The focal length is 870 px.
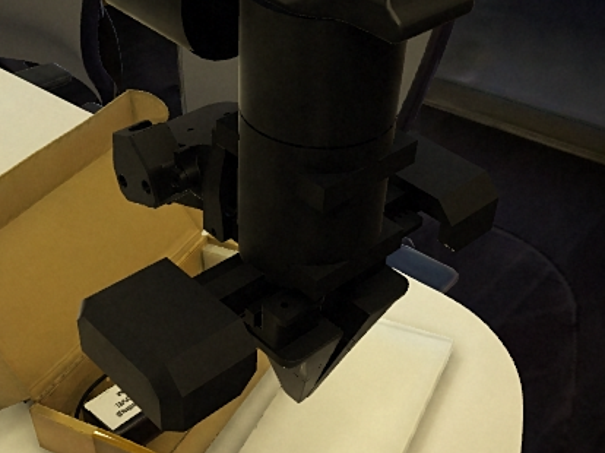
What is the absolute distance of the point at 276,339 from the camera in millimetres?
332

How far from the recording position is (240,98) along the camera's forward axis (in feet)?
0.99

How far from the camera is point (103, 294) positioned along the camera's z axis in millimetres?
309

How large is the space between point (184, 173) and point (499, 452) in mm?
437

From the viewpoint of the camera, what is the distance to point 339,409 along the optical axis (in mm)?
694

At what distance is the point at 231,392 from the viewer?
30.6 cm

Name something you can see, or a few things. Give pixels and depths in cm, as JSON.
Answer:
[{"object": "white slab", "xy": [347, 433], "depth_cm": 67.4}]

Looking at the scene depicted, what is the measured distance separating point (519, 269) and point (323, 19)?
1901mm

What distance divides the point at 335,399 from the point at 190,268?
0.666 ft

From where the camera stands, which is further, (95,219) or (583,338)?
(583,338)

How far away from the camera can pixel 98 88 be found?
153.0 cm

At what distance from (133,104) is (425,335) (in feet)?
1.11

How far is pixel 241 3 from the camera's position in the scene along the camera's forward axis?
28.0cm

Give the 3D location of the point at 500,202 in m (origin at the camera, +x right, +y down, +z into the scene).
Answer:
(0.525, -0.064, 2.324)

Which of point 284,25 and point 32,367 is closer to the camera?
point 284,25

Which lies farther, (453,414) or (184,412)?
(453,414)

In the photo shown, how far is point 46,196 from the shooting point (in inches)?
28.23

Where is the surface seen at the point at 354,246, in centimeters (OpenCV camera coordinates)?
(1.9, 0.7, 32.3)
